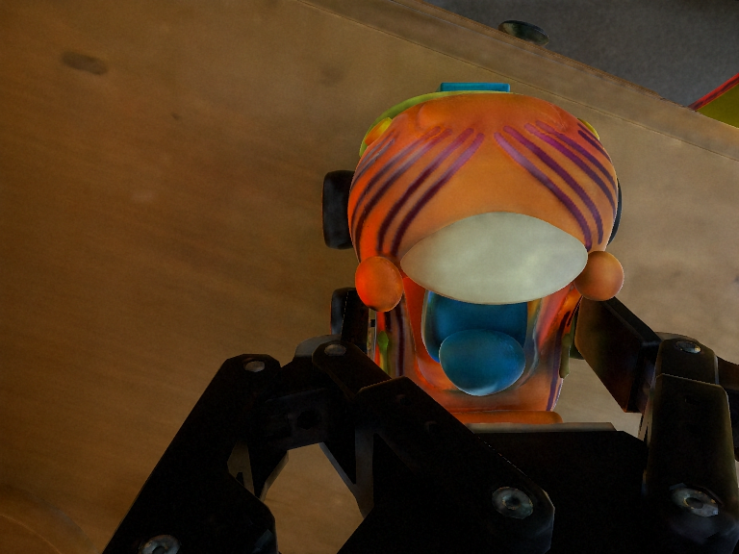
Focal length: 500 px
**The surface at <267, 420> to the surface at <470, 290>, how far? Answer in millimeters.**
60

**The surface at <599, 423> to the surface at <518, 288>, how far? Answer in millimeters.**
42

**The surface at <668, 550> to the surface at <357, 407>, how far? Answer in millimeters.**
54

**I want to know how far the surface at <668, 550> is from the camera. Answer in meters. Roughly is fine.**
0.07

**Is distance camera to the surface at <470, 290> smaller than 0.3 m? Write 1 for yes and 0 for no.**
1

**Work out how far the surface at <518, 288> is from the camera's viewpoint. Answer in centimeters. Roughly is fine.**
13

